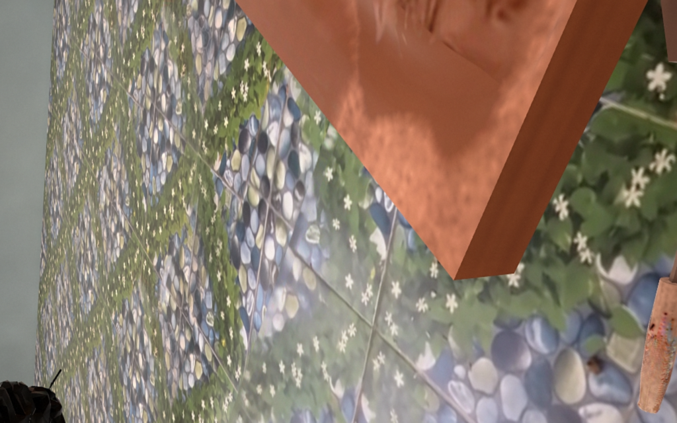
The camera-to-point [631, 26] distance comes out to 15.4 cm.
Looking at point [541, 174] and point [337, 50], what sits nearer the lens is point [541, 174].
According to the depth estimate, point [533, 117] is 15.7 cm from the camera.
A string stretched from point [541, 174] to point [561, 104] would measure 1.9 cm.
